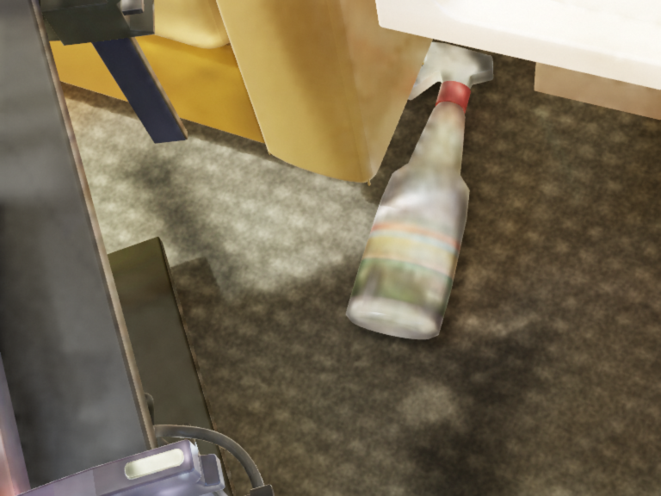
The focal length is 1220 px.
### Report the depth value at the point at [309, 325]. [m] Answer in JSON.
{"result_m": 1.205}

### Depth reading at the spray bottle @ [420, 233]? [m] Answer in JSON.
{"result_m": 1.166}

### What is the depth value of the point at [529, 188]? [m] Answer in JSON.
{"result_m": 1.231}

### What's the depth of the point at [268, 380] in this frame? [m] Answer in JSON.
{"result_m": 1.189}

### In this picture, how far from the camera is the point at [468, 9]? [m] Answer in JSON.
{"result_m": 0.502}

